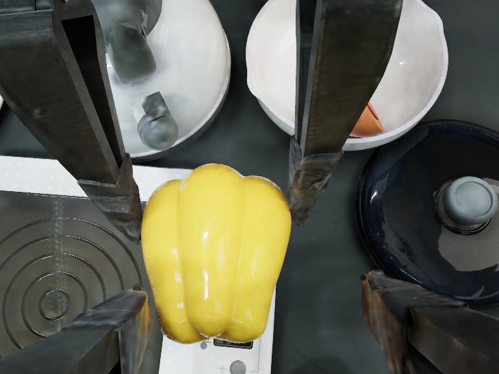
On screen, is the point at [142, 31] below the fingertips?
No
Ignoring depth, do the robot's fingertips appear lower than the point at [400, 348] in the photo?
No
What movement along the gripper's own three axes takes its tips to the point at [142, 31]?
4.6 cm to the left, 5.4 cm up and 12.0 cm forward
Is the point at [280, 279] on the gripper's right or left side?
Right
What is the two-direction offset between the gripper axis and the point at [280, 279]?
2.1 cm to the right and 8.4 cm down
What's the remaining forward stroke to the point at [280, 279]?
12.5 cm
